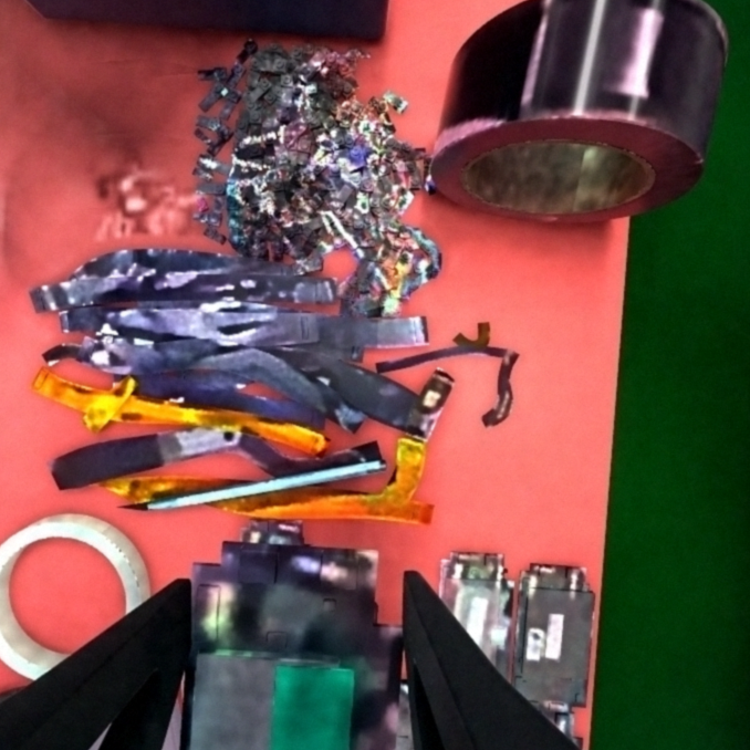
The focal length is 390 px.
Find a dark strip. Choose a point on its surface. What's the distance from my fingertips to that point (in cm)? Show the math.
Where the fingertips would meet: at (297, 599), depth ≈ 8.4 cm
Dark strip: at (116, 294), depth ≈ 24.5 cm
Forward = object depth - fingertip depth = 24.5 - 8.4 = 16.1 cm
Right of the fingertips ≈ -13.4 cm
Down from the fingertips ≈ -8.3 cm
Total distance = √(forward² + right² + down²) = √(16.1² + (-13.4)² + (-8.3)²) = 22.5 cm
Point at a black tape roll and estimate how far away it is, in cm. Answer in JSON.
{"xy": [614, 145], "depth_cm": 14.8}
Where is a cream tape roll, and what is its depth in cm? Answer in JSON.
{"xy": [4, 637], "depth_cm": 24.4}
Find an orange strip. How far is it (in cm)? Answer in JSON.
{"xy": [311, 503], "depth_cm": 24.9}
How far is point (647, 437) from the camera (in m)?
0.251
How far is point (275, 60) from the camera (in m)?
0.237
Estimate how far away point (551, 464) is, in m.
0.250
